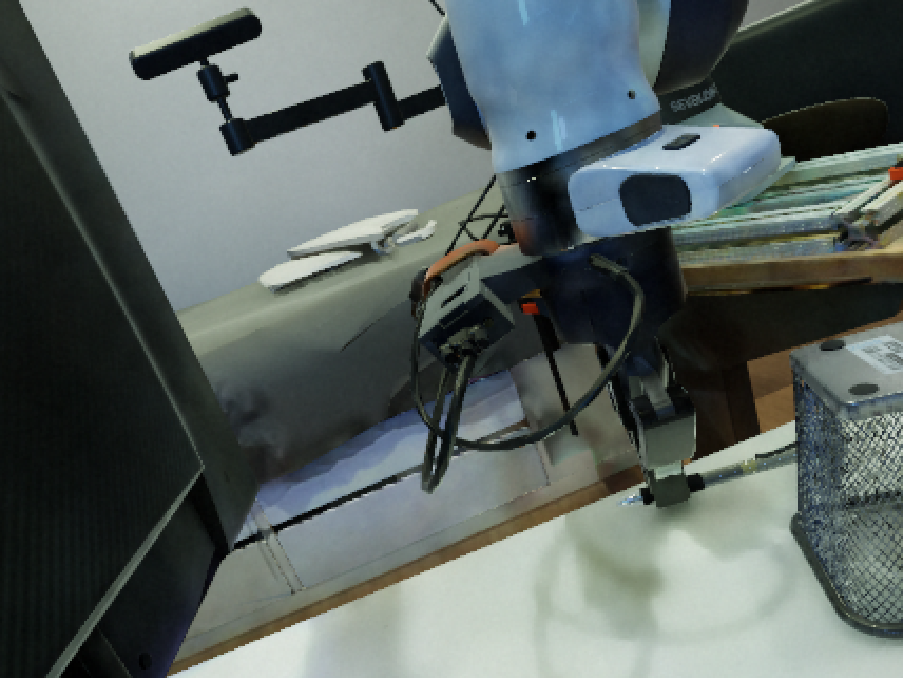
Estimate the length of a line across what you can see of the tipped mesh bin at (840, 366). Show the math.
True size ≈ 13.5 cm
Edges: (865, 332), (865, 633)
Apparent size = 633 - 332 = 301 px
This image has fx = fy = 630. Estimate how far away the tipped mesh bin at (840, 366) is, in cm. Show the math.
Distance from the camera = focal length * true size / apparent size = 630 * 13.5 / 301 = 28.3 cm
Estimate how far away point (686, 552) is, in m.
0.371
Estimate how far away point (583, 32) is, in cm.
28.0
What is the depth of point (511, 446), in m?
0.293
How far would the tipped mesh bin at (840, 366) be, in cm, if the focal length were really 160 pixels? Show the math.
Distance from the camera = focal length * true size / apparent size = 160 * 13.5 / 301 = 7.2 cm
